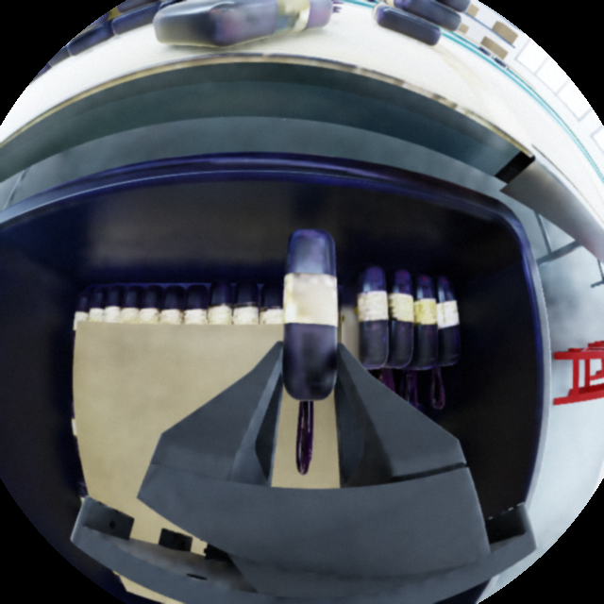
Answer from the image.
- Does the gap between the lens and the spot at pixel <293, 262> exceed 270 millimetres? Return JSON.
- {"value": false}
- i need the depth for the spot at pixel <320, 247>
[mm] Return JSON.
- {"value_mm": 113}
- Tell me whether the spot at pixel <463, 219> is closer to the camera than the spot at pixel <41, 320>. Return JSON.
- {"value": true}
- Which one's nearer, the spot at pixel <336, 451> or the spot at pixel <375, 321>? Return JSON.
- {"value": "spot at pixel <375, 321>"}
- Say the depth of the spot at pixel <395, 257>. [mm] Return JSON.
- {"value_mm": 198}
